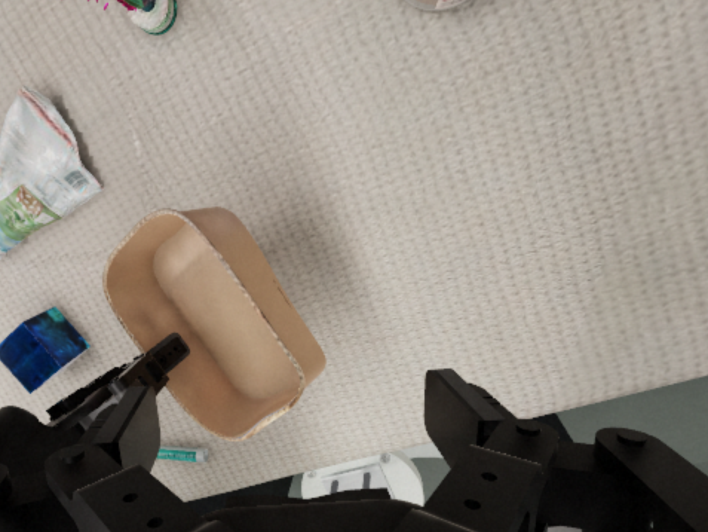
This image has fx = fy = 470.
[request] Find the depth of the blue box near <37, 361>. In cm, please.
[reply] Around 44.5 cm.
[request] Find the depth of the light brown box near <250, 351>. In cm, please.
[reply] Around 36.6 cm.
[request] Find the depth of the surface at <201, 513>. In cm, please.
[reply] Around 70.2 cm.
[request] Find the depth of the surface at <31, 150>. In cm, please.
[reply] Around 42.4 cm.
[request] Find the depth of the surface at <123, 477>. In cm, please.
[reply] Around 7.5 cm.
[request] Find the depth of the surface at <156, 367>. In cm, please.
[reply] Around 29.8 cm.
